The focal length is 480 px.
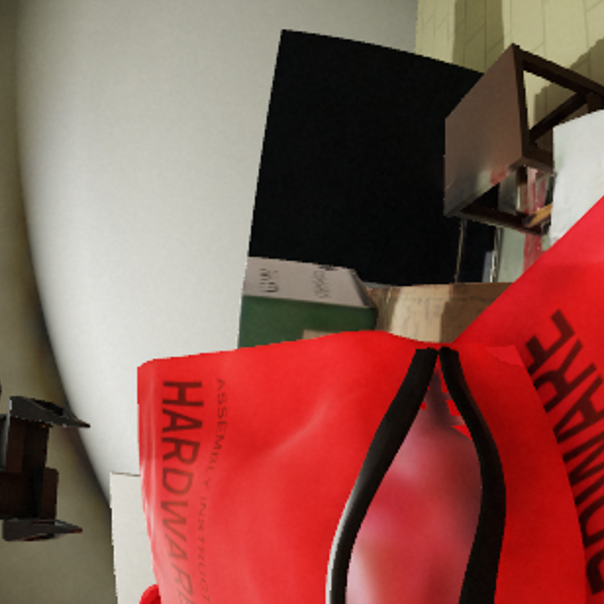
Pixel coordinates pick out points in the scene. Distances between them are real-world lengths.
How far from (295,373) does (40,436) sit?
41.1 cm

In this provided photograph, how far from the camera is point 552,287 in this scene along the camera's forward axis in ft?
0.38

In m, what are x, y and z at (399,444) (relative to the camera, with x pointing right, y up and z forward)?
(0.020, -0.029, 0.095)

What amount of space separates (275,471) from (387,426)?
0.119 ft

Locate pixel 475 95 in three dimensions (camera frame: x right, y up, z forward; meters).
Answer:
(0.479, 0.613, 1.234)

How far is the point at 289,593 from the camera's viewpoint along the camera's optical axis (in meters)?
0.09

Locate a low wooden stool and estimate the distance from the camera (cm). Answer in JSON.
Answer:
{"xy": [501, 144], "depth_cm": 106.7}

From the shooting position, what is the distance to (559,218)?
743 mm

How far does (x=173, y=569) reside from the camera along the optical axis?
0.520 feet

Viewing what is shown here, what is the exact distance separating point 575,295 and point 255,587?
11.0cm

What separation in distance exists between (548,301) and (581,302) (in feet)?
0.03

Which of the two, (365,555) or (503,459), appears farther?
(365,555)

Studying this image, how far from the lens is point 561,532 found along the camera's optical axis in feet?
0.27

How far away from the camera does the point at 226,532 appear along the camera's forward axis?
124 mm

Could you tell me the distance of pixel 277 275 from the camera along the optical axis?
0.52 m

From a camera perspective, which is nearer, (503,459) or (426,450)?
(503,459)

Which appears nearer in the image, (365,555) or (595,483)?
(595,483)

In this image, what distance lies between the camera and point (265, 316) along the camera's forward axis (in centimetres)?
45.2
